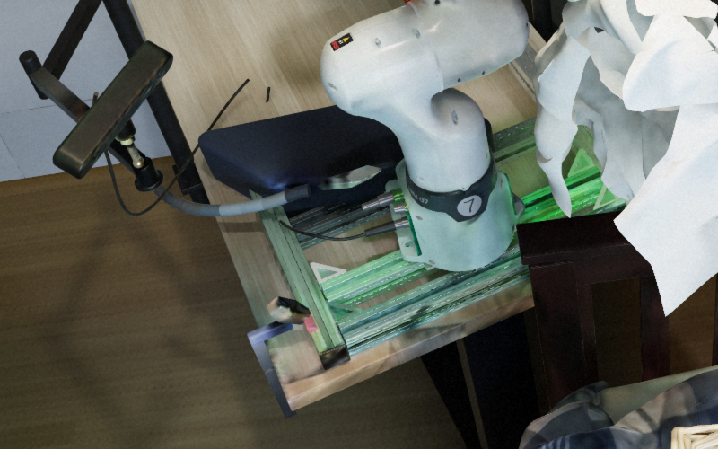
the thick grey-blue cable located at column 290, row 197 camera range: 166 centimeters
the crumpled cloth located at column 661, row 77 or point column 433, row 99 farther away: point column 433, row 99
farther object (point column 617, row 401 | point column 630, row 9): point column 617, row 401
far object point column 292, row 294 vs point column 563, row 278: point column 292, row 294
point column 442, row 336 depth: 156 centimeters
